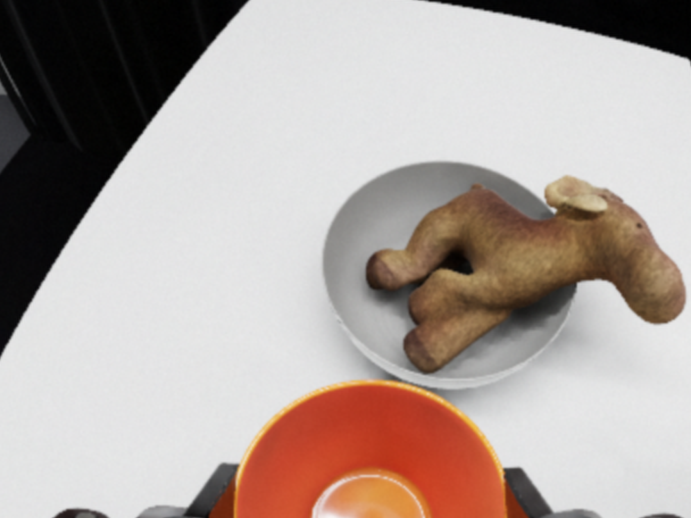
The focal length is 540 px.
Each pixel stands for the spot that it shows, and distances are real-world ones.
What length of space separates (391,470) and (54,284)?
36.1cm

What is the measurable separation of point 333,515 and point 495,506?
89mm

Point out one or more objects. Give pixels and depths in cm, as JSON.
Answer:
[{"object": "brown plush animal", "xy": [572, 243], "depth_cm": 29.7}]

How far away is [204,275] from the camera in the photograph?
0.429 metres

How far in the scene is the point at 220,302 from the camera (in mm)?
415

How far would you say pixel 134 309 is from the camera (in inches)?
16.33

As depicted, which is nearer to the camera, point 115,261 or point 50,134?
point 115,261

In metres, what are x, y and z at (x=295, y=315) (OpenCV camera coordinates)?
(-0.038, 0.043, 0.405)

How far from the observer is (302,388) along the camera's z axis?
1.221 ft

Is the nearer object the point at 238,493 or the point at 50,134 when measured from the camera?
the point at 238,493

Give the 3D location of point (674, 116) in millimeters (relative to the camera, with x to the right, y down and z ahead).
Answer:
(368, -155, 506)

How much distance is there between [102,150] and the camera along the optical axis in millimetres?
1577

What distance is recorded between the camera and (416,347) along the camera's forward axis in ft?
1.131

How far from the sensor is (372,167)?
484 mm

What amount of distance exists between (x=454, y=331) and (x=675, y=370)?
187mm

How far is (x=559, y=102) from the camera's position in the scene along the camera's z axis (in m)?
0.523

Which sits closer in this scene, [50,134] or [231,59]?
[231,59]

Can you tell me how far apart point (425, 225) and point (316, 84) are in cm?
26.2
